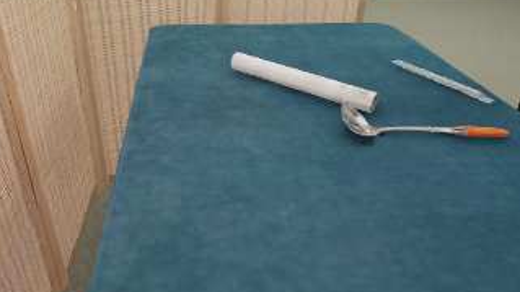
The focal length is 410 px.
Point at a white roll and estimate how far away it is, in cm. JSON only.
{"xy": [338, 90], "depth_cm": 75.4}
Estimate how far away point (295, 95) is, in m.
0.80
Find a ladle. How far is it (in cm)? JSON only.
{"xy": [357, 128], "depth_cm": 64.5}
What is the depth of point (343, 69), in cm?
91.4
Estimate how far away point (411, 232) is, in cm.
48.9
